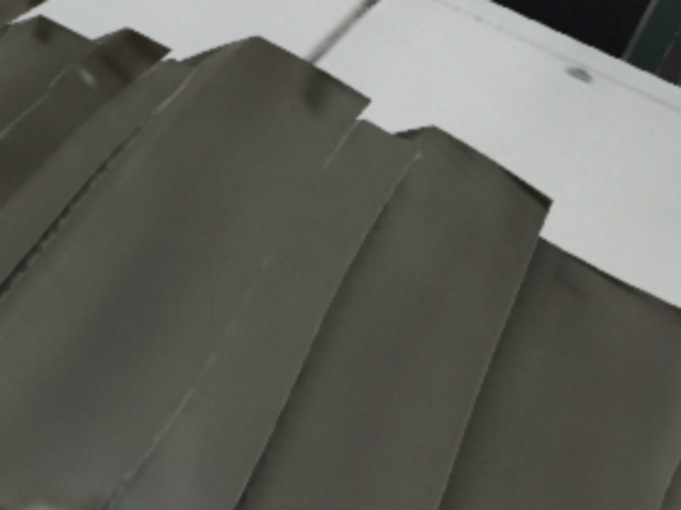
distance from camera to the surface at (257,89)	43.3 centimeters.
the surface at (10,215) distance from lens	35.7 centimeters.
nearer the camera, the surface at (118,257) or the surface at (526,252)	The surface at (118,257).
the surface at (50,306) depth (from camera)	32.9 centimeters.
